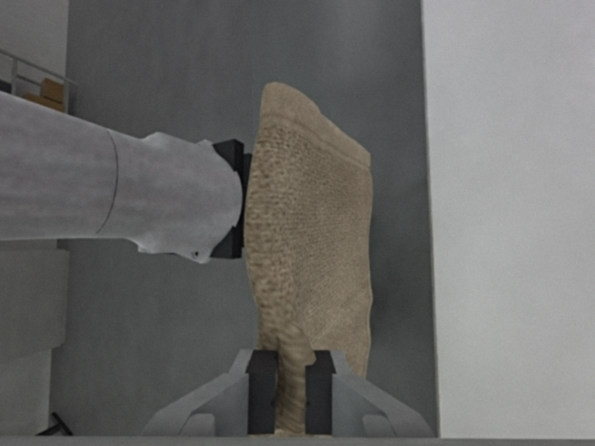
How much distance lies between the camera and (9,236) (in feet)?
0.532

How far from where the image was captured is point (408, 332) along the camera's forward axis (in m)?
0.924

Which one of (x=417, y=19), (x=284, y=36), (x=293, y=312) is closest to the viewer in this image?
(x=293, y=312)

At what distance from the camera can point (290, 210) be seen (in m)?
0.107

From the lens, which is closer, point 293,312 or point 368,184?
point 293,312

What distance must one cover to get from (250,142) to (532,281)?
1447mm

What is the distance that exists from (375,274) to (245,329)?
2.896ft

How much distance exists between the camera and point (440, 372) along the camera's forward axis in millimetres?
204

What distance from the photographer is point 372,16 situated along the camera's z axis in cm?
106.5

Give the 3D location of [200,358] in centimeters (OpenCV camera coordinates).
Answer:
(-68.5, 96.2, 155.1)

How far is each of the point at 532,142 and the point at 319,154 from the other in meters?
0.186

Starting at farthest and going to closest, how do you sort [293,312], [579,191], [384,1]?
[384,1], [579,191], [293,312]

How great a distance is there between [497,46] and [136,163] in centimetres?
34.4

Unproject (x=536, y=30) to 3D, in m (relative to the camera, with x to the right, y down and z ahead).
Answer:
(0.200, -0.162, 0.186)

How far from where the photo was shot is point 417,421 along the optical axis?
1.87 inches

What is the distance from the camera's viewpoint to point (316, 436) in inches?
5.46

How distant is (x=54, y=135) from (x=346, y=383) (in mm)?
241

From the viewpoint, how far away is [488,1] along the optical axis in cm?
20.2

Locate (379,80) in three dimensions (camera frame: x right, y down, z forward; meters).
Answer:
(0.384, -0.665, 1.033)

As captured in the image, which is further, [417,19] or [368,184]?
[417,19]

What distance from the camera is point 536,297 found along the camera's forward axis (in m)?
0.177

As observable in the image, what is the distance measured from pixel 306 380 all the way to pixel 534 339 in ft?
0.731

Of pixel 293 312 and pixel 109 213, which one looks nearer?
pixel 293 312
